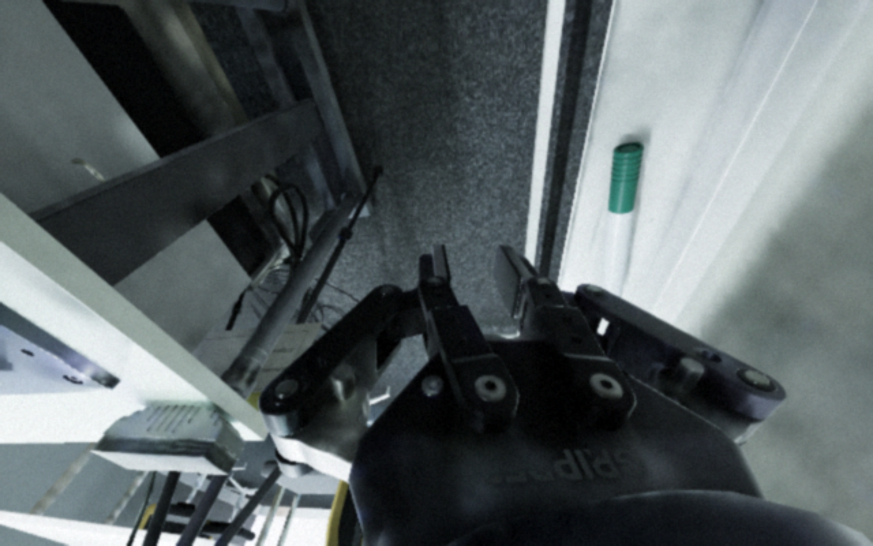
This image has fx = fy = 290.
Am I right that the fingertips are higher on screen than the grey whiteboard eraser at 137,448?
Yes
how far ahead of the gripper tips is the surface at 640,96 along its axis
4.8 cm
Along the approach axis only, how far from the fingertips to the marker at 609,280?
5.5 cm
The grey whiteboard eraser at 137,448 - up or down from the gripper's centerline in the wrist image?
Down
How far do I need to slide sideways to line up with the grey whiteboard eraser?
33.9 cm to the left
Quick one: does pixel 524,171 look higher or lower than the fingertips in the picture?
Higher
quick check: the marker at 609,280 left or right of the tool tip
Right
